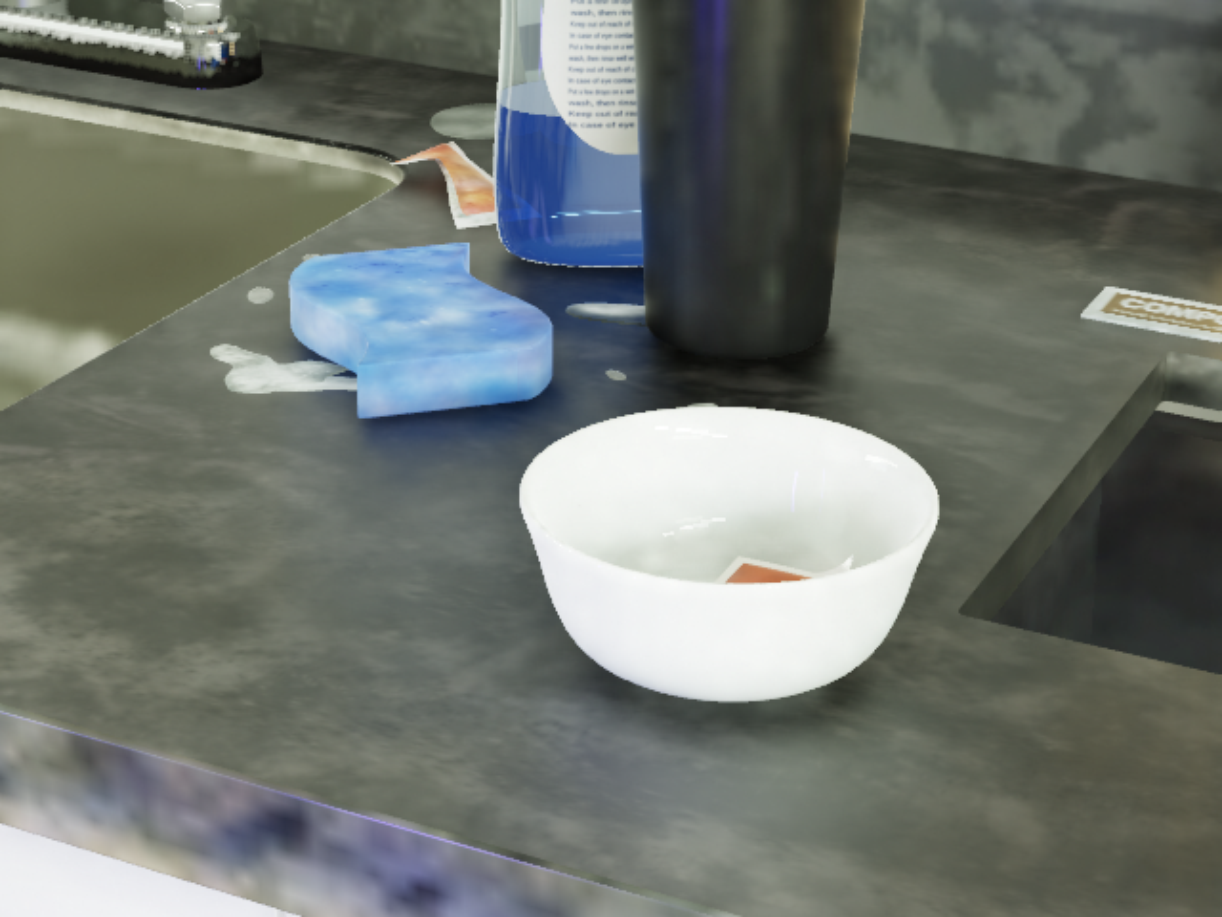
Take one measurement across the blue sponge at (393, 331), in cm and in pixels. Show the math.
Real span ~ 9.5 cm
Edges: (299, 340), (547, 317)
Span in the image = sqrt((547 - 299)**2 + (340 - 317)**2) = 249 px
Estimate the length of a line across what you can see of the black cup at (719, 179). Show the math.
Real span ~ 7.4 cm
Edges: (640, 179), (843, 179)
Span in the image = 843 - 640 = 203 px
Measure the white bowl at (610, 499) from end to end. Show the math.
Real span ~ 10.5 cm
Edges: (538, 554), (922, 554)
Span in the image = 922 - 538 = 384 px
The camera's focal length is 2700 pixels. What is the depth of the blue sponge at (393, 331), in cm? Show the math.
Distance = focal length * real span / span in the image = 2700 * 9.5 / 249 = 103.0 cm
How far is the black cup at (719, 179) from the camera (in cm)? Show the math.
Distance = focal length * real span / span in the image = 2700 * 7.4 / 203 = 98.4 cm
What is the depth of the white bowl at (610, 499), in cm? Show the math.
Distance = focal length * real span / span in the image = 2700 * 10.5 / 384 = 73.8 cm
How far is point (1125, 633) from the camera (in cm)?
107.6
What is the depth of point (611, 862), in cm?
68.8
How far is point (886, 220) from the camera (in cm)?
113.1
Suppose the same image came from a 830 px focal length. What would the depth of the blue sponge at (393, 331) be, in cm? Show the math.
Distance = focal length * real span / span in the image = 830 * 9.5 / 249 = 31.7 cm
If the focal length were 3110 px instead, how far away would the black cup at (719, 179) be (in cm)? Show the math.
Distance = focal length * real span / span in the image = 3110 * 7.4 / 203 = 113.4 cm
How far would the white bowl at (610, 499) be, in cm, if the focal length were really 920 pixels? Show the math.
Distance = focal length * real span / span in the image = 920 * 10.5 / 384 = 25.2 cm
